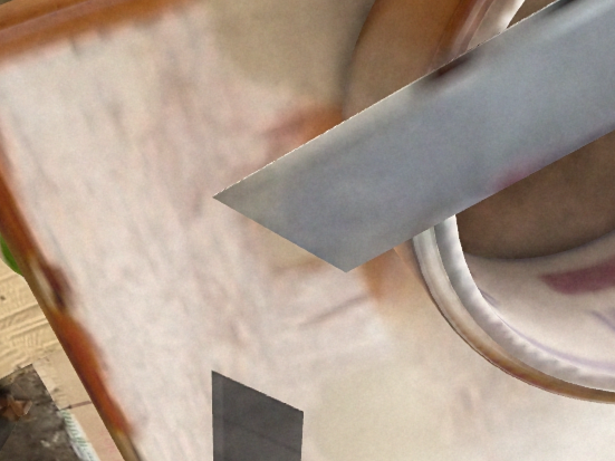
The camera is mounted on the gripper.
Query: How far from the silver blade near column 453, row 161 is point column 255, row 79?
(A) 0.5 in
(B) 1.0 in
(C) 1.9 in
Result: (C) 1.9 in
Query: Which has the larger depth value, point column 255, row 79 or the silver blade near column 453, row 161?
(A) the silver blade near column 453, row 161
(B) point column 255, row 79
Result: (B) point column 255, row 79
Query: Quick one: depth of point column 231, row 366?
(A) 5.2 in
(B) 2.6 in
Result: (A) 5.2 in
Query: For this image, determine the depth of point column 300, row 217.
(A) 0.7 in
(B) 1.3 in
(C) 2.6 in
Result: (C) 2.6 in
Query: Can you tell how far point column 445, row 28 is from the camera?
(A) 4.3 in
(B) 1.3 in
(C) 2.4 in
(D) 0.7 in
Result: (C) 2.4 in
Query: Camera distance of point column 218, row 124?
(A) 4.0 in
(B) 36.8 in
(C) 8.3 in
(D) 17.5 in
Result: (A) 4.0 in
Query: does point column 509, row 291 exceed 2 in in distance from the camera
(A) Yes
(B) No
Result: (A) Yes
